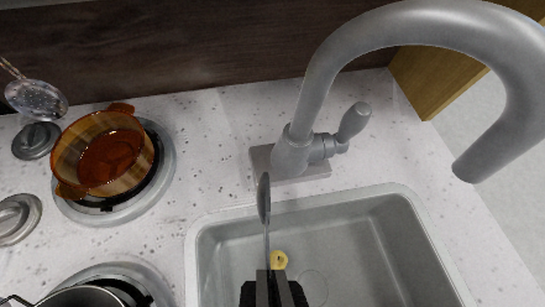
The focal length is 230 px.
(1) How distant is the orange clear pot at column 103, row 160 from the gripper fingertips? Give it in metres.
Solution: Approx. 0.231 m
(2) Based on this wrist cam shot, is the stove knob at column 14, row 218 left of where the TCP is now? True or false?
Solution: True
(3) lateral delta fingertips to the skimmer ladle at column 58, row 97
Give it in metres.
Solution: Left by 0.200 m
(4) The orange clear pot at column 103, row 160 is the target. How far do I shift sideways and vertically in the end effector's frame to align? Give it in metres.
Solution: Left by 0.173 m, up by 0.055 m
